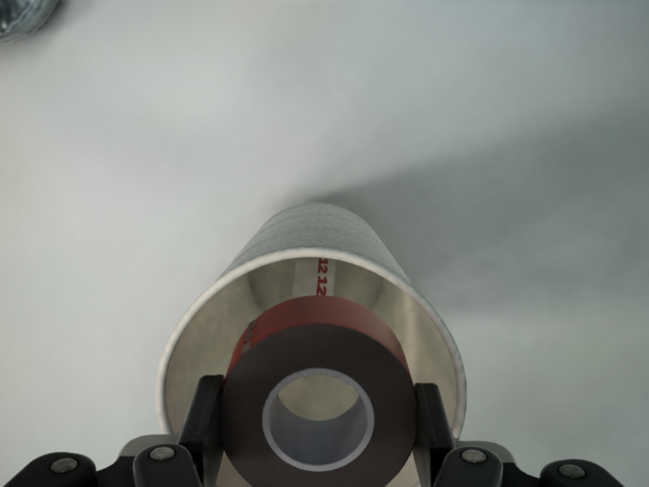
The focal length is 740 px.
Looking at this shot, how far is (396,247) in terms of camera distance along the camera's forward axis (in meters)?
0.34

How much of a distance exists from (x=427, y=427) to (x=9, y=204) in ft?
0.79

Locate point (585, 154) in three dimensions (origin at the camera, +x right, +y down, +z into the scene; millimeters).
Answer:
(116, -39, 329)

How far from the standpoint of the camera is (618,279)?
344 mm

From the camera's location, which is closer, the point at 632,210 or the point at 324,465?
the point at 324,465

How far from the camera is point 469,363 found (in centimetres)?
35.4

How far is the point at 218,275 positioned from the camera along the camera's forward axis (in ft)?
1.12

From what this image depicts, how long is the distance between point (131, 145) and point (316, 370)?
17.8 centimetres

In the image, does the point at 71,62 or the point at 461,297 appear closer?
the point at 71,62

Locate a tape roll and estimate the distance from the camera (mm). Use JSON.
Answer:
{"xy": [372, 426], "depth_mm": 194}

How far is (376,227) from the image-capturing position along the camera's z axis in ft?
1.11

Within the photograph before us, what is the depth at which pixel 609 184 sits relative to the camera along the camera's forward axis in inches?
13.10

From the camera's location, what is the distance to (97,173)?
13.03 inches

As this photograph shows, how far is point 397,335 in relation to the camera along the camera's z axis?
0.955ft

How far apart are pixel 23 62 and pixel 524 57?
215 mm

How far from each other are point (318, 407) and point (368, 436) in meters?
0.09

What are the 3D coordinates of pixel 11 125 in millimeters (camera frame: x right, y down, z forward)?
(-138, -52, 326)
